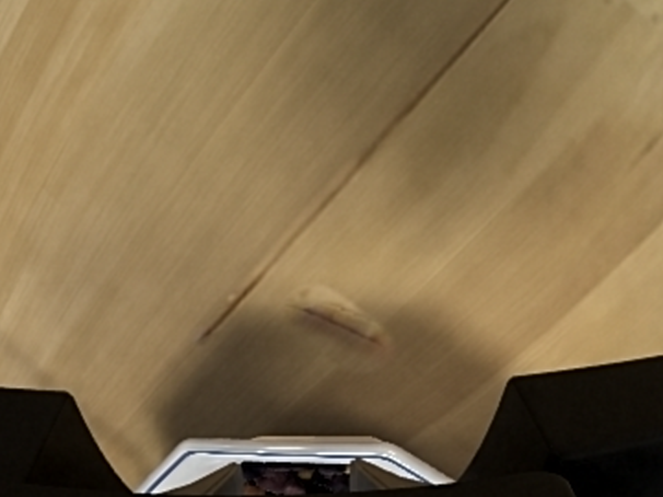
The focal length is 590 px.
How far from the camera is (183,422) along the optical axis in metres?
0.25

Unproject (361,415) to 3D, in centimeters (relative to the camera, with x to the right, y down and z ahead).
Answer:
(1.3, 6.7, 23.1)

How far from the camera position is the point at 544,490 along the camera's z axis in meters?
0.04

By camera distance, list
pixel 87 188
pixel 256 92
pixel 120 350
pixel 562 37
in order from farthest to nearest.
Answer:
pixel 120 350 > pixel 87 188 > pixel 256 92 > pixel 562 37

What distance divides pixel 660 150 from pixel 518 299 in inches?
2.80

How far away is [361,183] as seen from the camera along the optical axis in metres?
0.19

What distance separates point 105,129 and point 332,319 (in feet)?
0.36

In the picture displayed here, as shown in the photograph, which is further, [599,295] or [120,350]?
[120,350]

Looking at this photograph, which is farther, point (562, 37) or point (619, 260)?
point (619, 260)

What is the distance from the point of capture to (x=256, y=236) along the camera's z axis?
20.7cm

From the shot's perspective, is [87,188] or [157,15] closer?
[157,15]

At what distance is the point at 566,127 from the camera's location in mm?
175

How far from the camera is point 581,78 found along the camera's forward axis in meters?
0.17

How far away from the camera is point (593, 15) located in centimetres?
15.9

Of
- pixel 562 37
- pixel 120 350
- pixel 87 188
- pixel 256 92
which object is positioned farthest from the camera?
pixel 120 350

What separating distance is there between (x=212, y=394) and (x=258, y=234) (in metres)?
0.08

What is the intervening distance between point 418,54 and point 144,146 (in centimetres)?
10.1

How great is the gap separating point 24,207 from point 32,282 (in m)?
0.04

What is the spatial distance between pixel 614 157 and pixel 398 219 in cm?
7.6

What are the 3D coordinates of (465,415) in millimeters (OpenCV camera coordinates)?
(53, 66, 224)

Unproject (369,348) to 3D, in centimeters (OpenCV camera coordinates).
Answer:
(1.4, 3.8, 21.8)

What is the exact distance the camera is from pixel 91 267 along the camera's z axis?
22.6 centimetres

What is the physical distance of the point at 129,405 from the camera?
9.95 inches
